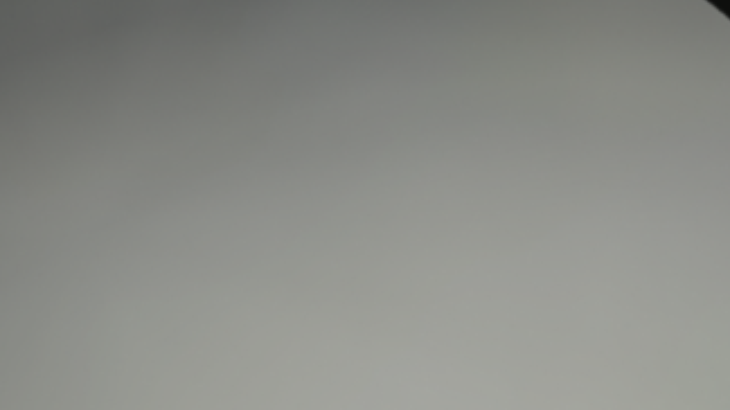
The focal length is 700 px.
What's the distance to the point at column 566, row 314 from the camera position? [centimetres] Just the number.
39.4
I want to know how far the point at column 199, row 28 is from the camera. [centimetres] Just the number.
51.6
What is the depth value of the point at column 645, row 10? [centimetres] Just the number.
56.4
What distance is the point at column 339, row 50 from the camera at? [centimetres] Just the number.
51.2
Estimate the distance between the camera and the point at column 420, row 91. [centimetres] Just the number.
49.2
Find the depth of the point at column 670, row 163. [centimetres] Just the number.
46.9
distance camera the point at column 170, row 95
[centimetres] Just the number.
47.2
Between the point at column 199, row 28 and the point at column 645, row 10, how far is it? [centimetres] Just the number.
34.0
